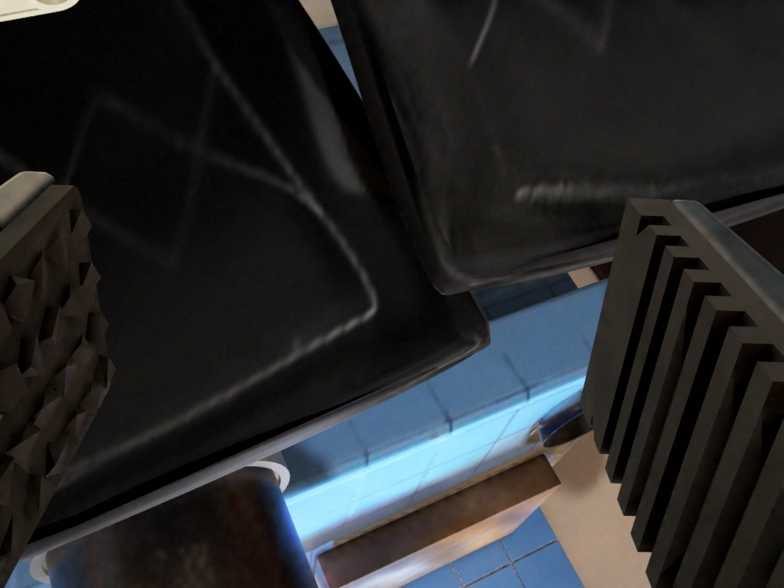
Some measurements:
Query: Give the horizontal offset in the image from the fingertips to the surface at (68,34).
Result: In the left-right direction, the surface at (68,34) is displaced from the claw by 15.8 centimetres left.
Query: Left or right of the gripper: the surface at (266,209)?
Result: The surface at (266,209) is positioned to the gripper's left.
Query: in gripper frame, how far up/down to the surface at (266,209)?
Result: The gripper's vertical error to the surface at (266,209), expressed in its own frame, is 10.3 centimetres down.
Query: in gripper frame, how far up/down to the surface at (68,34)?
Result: The up/down move of the end effector in its own frame that lines it up with the surface at (68,34) is 3.2 centimetres down.
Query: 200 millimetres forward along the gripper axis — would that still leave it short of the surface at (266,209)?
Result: yes
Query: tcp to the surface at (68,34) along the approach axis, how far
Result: The surface at (68,34) lies ahead of the gripper tips, along the gripper axis, by 32.9 centimetres.
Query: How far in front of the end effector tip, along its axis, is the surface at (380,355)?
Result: The remaining forward travel before the fingers are even with the surface at (380,355) is 21.2 centimetres.
